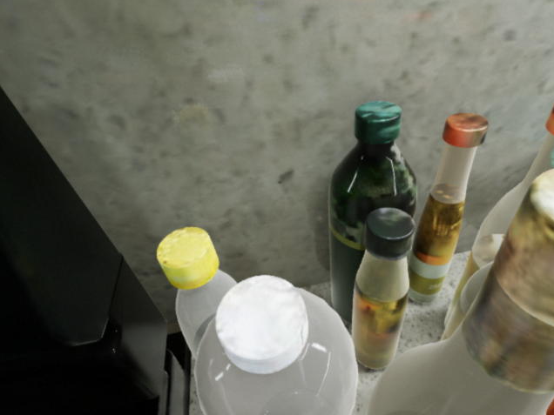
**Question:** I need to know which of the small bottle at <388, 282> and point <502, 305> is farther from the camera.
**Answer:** small bottle at <388, 282>

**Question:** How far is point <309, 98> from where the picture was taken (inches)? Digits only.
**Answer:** 9.7

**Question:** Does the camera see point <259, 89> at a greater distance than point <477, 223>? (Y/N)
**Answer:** N

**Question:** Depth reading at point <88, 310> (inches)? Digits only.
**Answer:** 7.6

